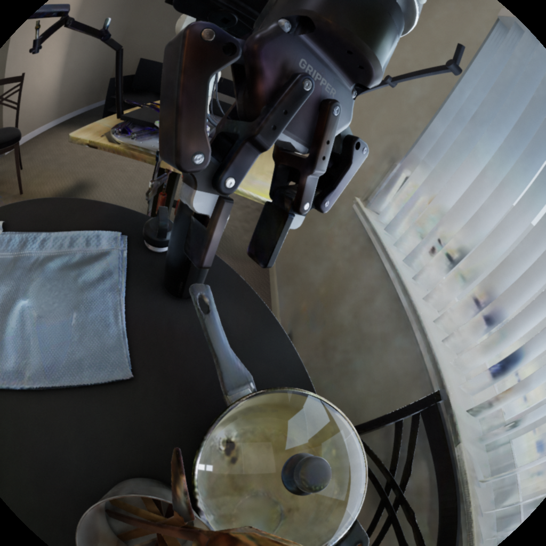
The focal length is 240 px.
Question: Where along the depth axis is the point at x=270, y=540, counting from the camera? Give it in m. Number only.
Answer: 0.089

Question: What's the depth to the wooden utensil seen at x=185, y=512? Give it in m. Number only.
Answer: 0.115

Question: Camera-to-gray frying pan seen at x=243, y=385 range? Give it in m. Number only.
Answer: 0.328

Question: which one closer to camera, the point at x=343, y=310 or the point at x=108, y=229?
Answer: point at x=108, y=229

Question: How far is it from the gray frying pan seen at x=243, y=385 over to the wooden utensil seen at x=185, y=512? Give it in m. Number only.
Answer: 0.216

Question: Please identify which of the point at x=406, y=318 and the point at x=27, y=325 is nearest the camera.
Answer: point at x=27, y=325

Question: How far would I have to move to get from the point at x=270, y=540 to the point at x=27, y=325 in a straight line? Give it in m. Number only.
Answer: 0.440

